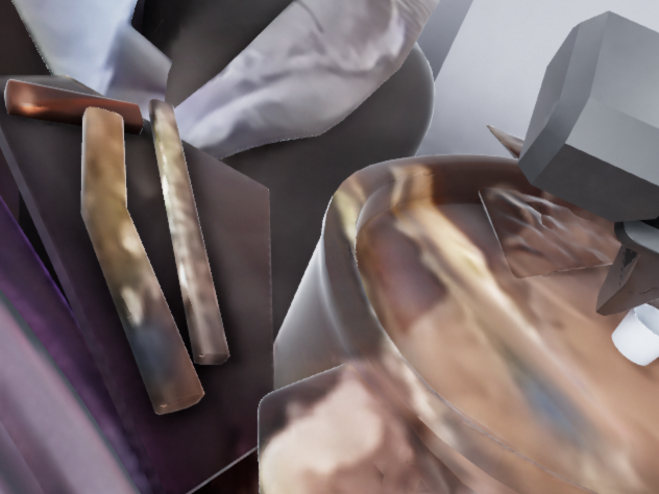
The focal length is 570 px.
closer to viewer point (x=89, y=202) vs point (x=310, y=231):
point (x=89, y=202)
range to the long thin stick at (x=196, y=274):
251 millimetres
distance between point (x=310, y=231) and point (x=556, y=403):
469 millimetres
depth to the bent flat stick at (x=117, y=244):
232 millimetres
sensor-to-point (x=639, y=252) distance:
172 millimetres
camera depth of point (x=209, y=470):
203 millimetres
camera-to-point (x=317, y=326) distance:
206 millimetres
range offset point (x=145, y=89) behind point (x=556, y=403):
230 millimetres
